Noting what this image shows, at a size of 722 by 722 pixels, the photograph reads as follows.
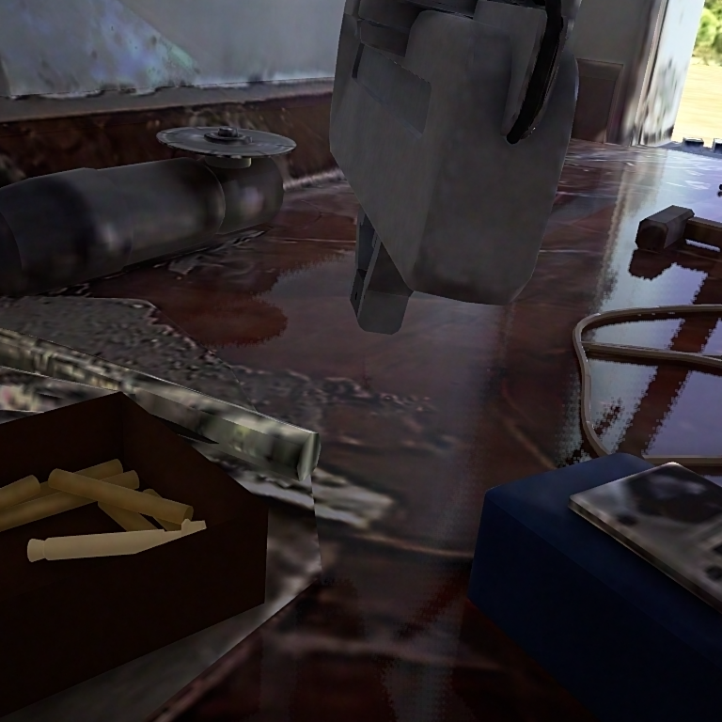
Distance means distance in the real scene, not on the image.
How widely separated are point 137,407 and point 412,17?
0.18 m

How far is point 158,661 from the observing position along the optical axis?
272mm

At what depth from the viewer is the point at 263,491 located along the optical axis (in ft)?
1.20

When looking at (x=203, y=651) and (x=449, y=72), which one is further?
(x=203, y=651)

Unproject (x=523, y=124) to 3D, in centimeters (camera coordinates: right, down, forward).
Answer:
(4.2, -6.1, 20.9)

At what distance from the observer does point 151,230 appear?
612 mm

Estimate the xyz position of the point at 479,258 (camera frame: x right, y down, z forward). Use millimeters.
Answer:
(33, -29, 226)

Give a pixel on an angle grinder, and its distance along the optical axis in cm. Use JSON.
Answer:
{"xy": [171, 205], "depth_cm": 62.4}

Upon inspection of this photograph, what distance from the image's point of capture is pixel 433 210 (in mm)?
220

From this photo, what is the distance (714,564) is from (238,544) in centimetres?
15.4

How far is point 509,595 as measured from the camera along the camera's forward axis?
295 mm

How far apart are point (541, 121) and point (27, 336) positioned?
1.045ft

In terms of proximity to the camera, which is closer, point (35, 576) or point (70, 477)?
point (35, 576)

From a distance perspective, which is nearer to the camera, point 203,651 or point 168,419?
point 203,651

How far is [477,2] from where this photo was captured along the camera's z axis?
0.25m

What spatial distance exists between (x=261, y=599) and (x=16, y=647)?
0.09 meters

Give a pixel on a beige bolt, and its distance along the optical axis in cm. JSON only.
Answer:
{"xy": [119, 541], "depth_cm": 29.2}

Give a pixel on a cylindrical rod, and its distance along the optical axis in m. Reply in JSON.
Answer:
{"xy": [96, 486], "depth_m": 0.315}

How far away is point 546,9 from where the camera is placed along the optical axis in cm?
20.1

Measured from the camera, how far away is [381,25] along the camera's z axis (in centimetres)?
27.9

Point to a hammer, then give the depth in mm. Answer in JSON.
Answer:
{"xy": [659, 231], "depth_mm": 777}
